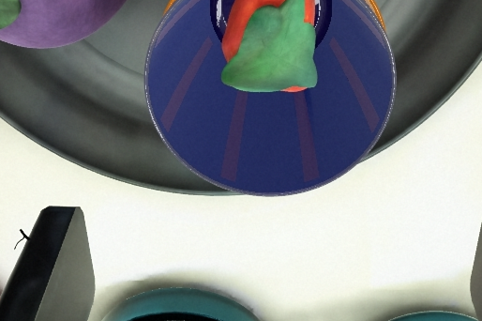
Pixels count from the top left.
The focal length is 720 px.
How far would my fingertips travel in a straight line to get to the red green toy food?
Approx. 0.112 m
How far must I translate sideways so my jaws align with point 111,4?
Left by 0.059 m
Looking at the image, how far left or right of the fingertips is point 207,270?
Left by 0.036 m
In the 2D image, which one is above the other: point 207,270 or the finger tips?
The finger tips
